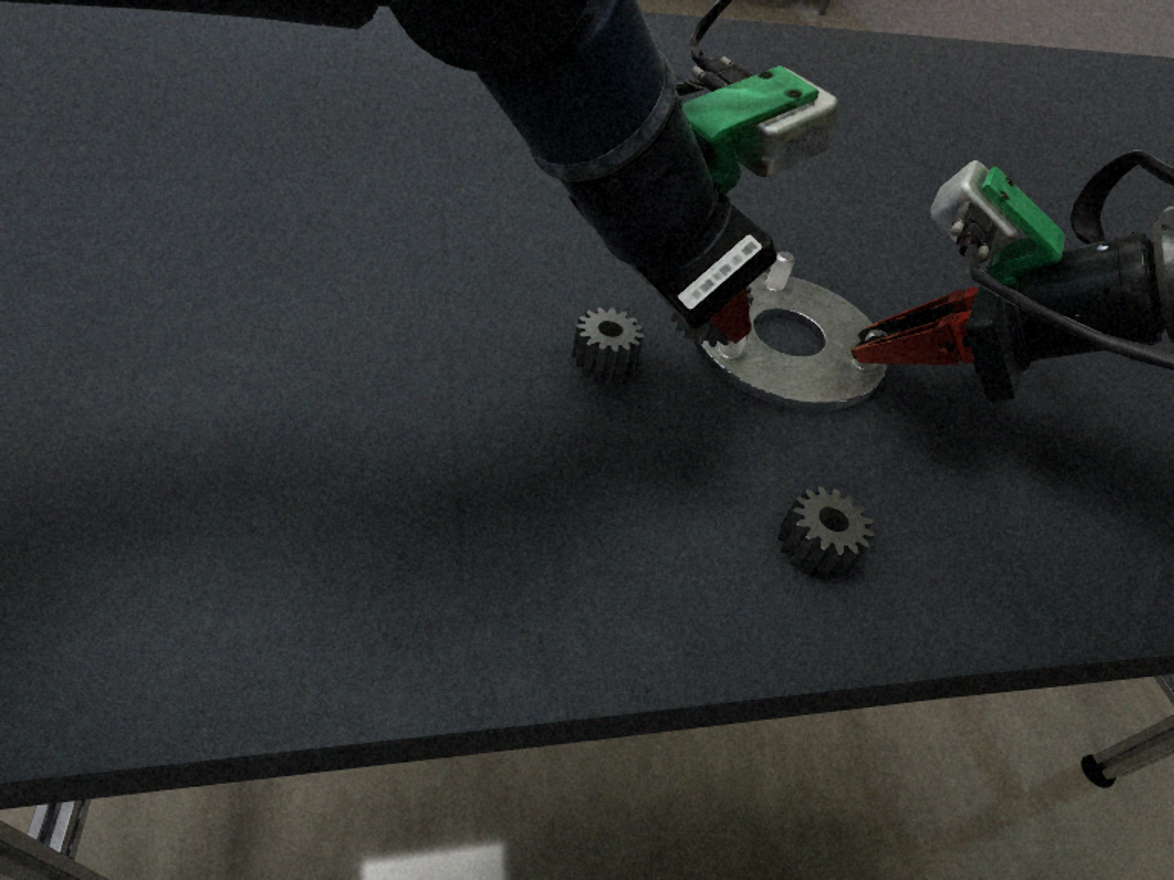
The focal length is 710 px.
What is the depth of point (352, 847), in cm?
103.7
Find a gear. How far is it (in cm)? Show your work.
Pixel: (815, 540)
Endpoints: (802, 572), (849, 495)
Span in pixels = sqrt((849 - 802)**2 + (572 - 495)**2) = 90 px
Physical span ~ 4.8 cm
Depth = focal length * physical span / span in pixels = 710 * 4.8 / 90 = 37.9 cm
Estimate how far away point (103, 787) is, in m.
0.281
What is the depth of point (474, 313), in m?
0.475
